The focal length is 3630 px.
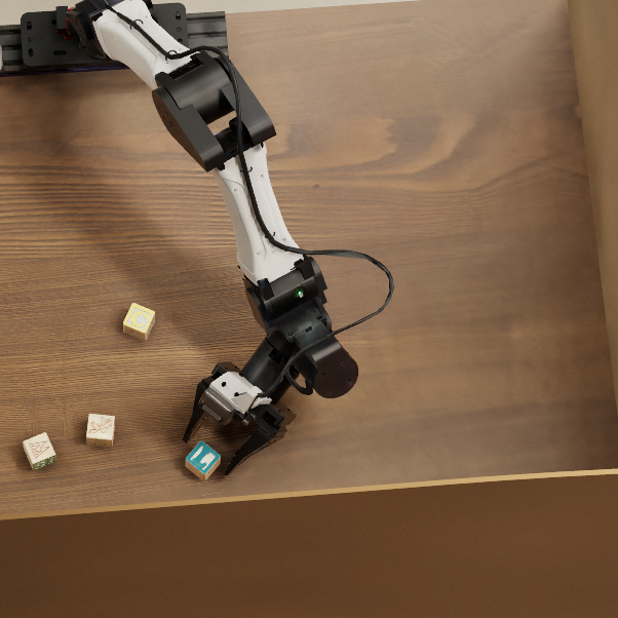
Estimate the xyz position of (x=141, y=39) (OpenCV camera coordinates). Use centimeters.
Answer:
(-19.1, -30.7, 413.8)

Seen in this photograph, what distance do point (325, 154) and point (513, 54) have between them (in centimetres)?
26.6

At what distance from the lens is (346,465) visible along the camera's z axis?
4258mm

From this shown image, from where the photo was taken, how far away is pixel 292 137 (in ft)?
14.388

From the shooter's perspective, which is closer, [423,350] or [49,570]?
[49,570]

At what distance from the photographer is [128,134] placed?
4.378 m

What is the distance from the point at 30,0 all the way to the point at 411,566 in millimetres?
1694

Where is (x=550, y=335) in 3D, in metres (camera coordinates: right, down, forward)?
(0.288, 0.031, 4.318)

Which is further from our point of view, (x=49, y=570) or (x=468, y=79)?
(x=468, y=79)

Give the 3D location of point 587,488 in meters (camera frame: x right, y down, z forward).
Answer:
(0.271, 0.174, 3.526)

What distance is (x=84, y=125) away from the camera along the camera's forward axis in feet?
14.370

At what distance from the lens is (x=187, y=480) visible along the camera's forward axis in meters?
4.245

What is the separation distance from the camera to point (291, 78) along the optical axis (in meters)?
4.409

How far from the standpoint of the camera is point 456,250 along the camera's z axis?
434.7cm

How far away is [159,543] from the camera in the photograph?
358.8 centimetres

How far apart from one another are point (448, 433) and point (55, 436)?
0.461m

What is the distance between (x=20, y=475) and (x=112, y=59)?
1.633ft

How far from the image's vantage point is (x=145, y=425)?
426.4 cm

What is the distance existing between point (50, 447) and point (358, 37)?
0.645m

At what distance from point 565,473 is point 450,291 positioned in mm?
874
